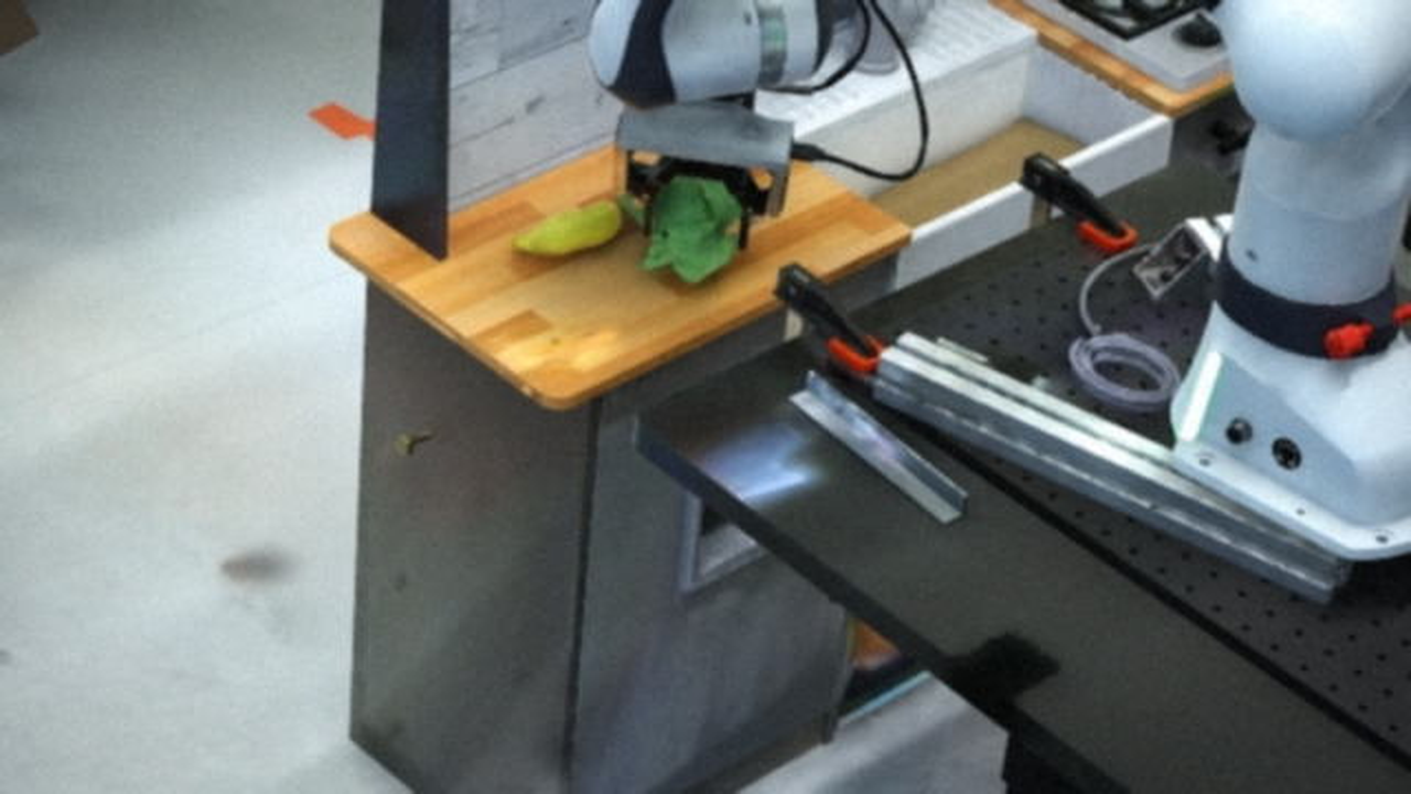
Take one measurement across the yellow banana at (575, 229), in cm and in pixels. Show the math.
Physical size ≈ 9.5 cm
Edge pixels: (513, 249), (621, 216)
Size in the image = √((621 - 513)² + (249 - 216)²) = 113 px
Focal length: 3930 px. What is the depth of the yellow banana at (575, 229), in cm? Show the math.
Depth = focal length × physical size / size in the image = 3930 × 9.5 / 113 = 330.4 cm
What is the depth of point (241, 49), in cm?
448.2
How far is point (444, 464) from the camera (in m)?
3.262
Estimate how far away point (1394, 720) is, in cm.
256.7
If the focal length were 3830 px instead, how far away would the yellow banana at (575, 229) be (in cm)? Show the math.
Depth = focal length × physical size / size in the image = 3830 × 9.5 / 113 = 322.0 cm
